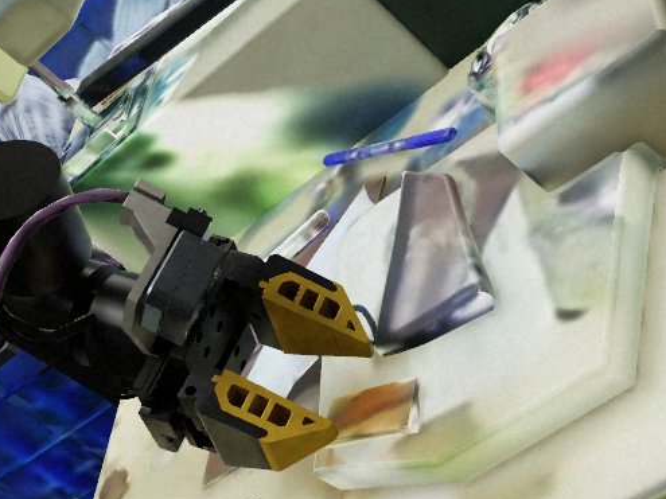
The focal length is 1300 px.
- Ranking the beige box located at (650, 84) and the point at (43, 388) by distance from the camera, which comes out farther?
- the point at (43, 388)
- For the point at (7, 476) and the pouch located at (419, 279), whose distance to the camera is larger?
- the point at (7, 476)
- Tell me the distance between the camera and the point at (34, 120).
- 148.4 cm
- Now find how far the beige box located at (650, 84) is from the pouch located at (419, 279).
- 16.4 cm
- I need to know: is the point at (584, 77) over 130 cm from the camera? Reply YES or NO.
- NO
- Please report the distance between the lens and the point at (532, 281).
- 64.6 cm
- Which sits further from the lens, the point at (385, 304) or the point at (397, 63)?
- the point at (397, 63)
